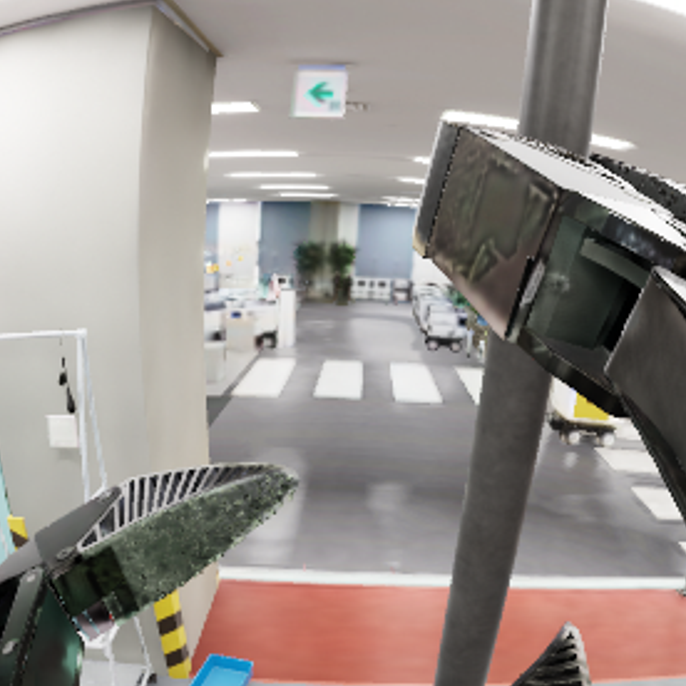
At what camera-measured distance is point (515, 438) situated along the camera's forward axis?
0.473 feet

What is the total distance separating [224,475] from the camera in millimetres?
172

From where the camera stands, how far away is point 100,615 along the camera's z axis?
145 millimetres

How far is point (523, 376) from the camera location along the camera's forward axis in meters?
0.14

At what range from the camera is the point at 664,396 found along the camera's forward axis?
6.4 cm

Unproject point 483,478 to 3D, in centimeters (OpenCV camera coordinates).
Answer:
(3.7, 3.5, 15.0)

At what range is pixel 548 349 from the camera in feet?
0.27

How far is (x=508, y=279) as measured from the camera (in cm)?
8.8

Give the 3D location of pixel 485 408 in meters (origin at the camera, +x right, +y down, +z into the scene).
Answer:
(0.036, 0.016, 0.148)

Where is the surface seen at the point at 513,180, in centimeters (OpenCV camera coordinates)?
(2.4, -2.5, 8.6)

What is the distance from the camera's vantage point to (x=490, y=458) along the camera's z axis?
148mm

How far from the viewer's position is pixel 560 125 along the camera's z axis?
127 mm
